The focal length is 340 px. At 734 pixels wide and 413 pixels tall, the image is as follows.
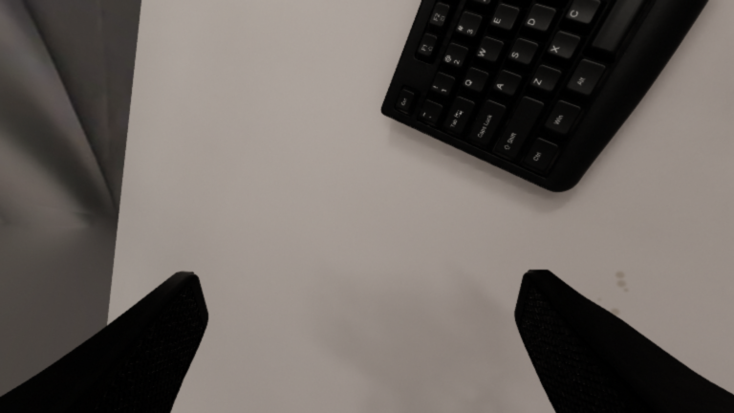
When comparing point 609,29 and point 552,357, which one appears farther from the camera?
point 609,29

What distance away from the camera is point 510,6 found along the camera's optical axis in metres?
0.204

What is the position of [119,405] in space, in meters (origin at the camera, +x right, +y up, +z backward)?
(-0.052, -0.042, -0.072)

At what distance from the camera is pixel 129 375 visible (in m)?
0.075

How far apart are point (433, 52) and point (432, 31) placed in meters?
0.018

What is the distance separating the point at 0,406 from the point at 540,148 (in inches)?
9.42

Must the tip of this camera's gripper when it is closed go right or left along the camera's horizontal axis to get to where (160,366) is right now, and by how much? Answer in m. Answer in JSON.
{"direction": "left", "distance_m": 0.050}

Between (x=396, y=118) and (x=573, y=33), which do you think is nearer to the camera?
(x=573, y=33)

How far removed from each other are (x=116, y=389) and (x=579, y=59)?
0.246 m

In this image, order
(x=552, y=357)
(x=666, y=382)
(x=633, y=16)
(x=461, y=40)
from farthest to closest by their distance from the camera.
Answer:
(x=461, y=40) > (x=633, y=16) > (x=552, y=357) > (x=666, y=382)

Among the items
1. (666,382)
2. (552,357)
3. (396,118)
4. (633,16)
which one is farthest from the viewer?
(396,118)

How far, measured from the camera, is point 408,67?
24.4 centimetres

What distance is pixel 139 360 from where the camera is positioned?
79mm

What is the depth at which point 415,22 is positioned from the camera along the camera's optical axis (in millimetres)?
236

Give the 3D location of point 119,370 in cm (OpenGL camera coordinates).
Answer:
(-5.2, -3.5, -7.2)

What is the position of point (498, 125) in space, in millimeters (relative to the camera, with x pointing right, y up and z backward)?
(85, 52, -220)

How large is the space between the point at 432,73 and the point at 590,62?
0.304ft

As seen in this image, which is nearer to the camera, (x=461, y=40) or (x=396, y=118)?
(x=461, y=40)

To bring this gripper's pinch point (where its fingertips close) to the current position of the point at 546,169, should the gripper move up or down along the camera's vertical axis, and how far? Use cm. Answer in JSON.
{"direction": "up", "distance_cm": 5.3}

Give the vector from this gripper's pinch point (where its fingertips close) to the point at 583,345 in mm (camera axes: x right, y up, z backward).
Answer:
(51, -2, 26)

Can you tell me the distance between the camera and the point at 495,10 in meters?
0.209

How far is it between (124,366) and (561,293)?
0.350 feet

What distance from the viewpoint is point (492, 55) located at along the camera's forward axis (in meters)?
0.214

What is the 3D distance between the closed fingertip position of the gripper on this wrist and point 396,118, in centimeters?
18.1

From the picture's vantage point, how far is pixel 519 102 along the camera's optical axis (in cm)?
21.2

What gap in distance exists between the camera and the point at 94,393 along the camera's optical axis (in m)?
0.065
